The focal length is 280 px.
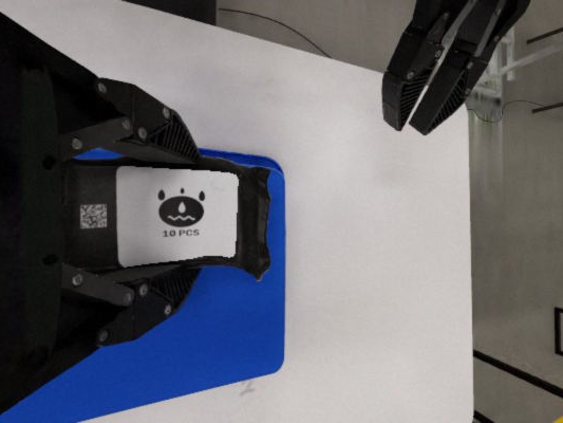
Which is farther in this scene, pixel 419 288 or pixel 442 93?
pixel 419 288

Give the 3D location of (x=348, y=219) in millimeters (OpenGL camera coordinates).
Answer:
(93, -11, -375)

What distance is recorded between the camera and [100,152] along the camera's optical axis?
0.683 feet

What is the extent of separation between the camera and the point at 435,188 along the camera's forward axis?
0.437 metres

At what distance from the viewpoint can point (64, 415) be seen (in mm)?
197

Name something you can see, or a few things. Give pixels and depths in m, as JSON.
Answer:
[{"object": "black-framed furniture", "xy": [545, 386], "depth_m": 1.055}]

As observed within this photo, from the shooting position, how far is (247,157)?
1.054ft

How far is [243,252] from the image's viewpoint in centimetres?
17.6

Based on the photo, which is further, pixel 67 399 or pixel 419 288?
pixel 419 288

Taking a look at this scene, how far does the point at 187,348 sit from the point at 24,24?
311mm

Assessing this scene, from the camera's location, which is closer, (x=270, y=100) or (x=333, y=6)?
(x=270, y=100)

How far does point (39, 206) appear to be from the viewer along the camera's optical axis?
6.9cm

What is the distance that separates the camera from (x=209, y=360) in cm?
23.1

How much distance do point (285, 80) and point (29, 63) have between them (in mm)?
310

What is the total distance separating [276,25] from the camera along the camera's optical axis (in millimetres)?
1148

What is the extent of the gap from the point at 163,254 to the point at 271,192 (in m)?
0.118

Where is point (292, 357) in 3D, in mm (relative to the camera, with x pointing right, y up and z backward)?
(15, -182, -343)

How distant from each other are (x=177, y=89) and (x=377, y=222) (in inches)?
11.92
